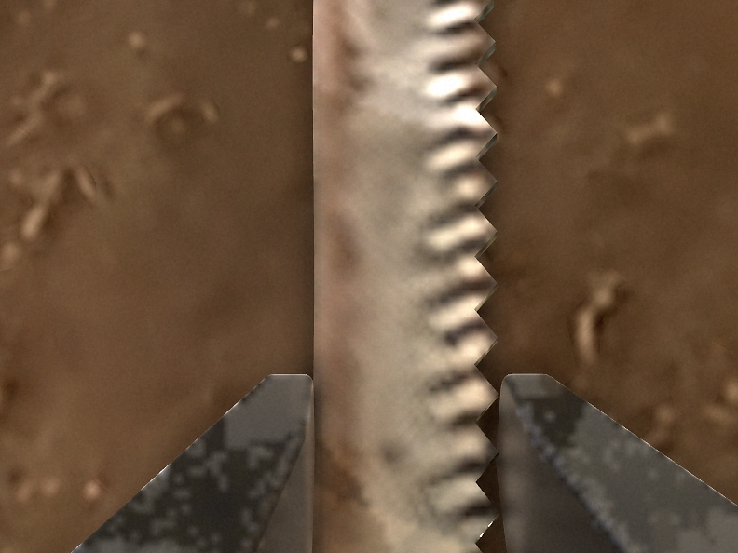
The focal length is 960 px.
Prompt: What's the distance from my viewpoint to the point at <189, 260>? Use a full sentence.
Response: The camera sees the point at <189, 260> at a depth of 5.0 inches.

Prompt: Need depth of the point at <2, 534> from the camera. Use a full sentence.
Response: Relative to the camera, the point at <2, 534> sits at a depth of 4.7 inches.

Prompt: What distance separates the point at <329, 113> from the point at <2, 534>? Use a full sentence.
Response: The estimated distance from the point at <2, 534> to the point at <329, 113> is 2.6 inches.

